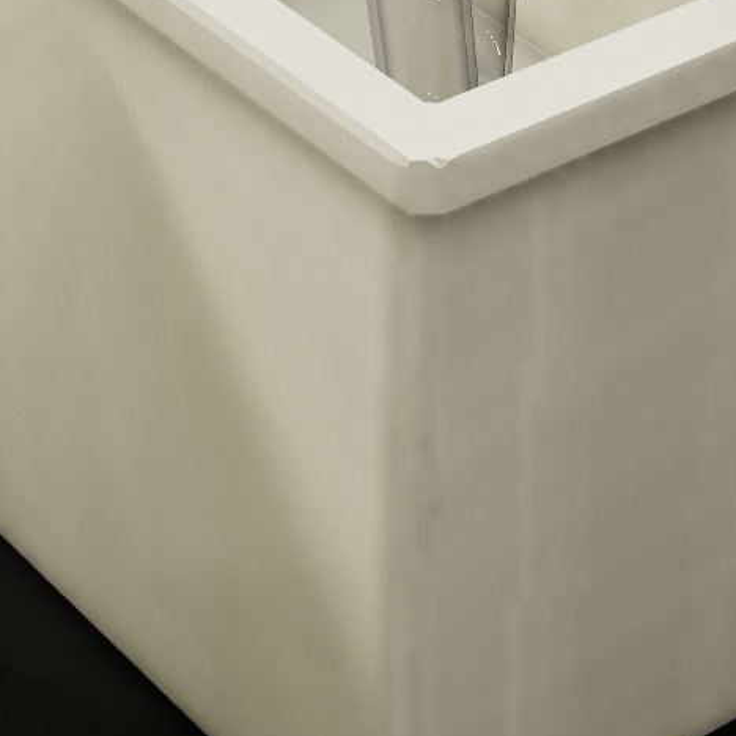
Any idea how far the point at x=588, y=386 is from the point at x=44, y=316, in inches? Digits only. 3.2
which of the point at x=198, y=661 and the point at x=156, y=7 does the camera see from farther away point at x=198, y=661
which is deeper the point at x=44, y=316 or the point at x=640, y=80 point at x=44, y=316
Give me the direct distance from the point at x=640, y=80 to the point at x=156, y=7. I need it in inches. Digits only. 2.2
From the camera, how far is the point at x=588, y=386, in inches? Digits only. 13.9
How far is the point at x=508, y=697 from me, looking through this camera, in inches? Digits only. 14.7
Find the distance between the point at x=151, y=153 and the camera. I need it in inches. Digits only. 14.1
